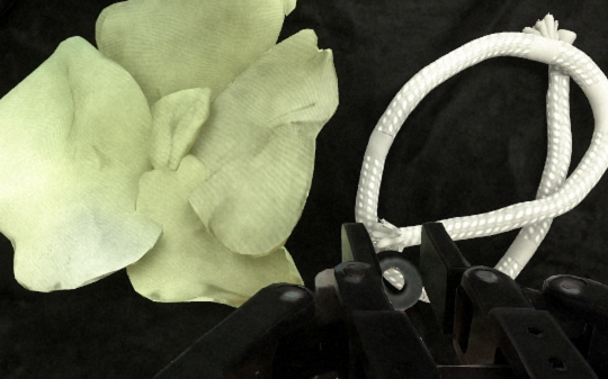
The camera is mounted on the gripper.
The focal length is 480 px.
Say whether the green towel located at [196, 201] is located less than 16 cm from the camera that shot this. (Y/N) N.
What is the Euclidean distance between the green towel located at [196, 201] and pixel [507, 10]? 23.2 cm.
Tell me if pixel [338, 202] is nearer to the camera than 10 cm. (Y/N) N.
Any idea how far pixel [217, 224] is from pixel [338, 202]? 9.0 cm.
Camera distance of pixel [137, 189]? 24.4 cm.
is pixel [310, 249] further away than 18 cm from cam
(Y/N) Y.
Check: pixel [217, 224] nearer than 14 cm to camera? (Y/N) N.
